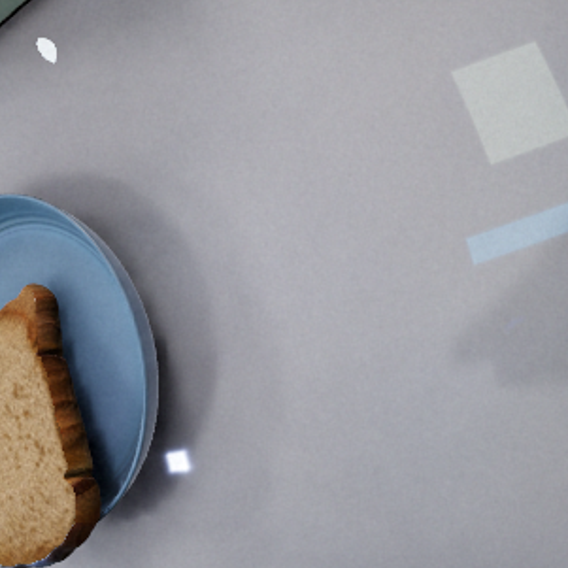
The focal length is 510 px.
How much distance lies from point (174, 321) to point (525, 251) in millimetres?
175

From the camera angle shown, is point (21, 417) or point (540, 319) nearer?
point (540, 319)

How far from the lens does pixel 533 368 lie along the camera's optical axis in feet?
0.69

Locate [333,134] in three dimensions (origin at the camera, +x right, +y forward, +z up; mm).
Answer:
(25, 236, 70)

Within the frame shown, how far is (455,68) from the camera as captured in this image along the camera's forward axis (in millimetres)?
218

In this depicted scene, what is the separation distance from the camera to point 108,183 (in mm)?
274

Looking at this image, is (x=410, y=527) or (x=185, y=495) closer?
(x=410, y=527)

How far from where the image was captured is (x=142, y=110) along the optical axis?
267 millimetres

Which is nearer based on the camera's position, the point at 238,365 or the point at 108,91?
the point at 238,365

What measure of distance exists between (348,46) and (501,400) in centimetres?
17.8

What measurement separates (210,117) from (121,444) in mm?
184

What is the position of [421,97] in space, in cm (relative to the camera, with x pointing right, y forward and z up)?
(6.7, 22.3, 8.4)

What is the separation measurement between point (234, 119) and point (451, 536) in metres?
0.23

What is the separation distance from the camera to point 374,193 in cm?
23.1

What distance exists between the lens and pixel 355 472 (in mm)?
234

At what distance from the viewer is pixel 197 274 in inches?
10.16

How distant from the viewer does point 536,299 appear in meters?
0.21

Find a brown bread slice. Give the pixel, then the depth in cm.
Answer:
(10,455), 24.1 cm
